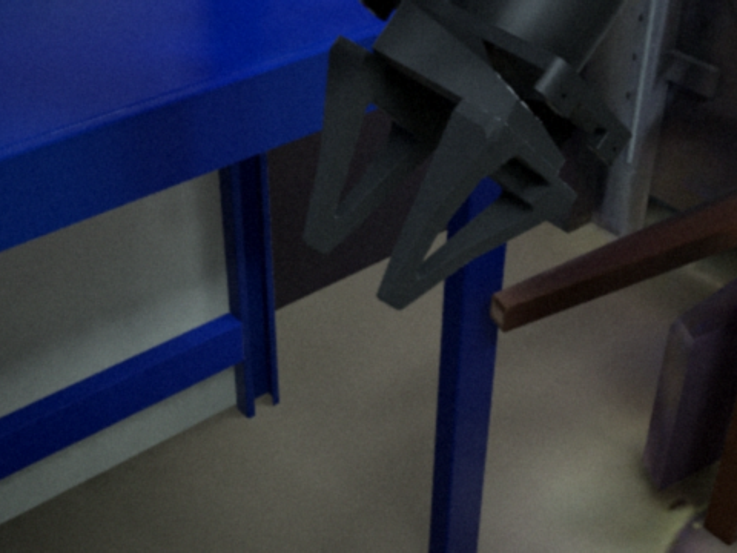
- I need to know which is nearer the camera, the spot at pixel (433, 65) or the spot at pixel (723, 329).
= spot at pixel (433, 65)
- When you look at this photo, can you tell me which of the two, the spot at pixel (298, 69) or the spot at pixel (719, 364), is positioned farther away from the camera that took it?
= spot at pixel (719, 364)
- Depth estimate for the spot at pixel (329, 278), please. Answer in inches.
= 68.3
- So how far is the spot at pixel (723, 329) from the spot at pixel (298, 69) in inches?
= 27.4
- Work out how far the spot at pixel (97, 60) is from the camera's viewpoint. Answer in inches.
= 30.2
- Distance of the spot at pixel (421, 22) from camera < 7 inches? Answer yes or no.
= no
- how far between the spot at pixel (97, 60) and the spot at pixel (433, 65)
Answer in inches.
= 16.4
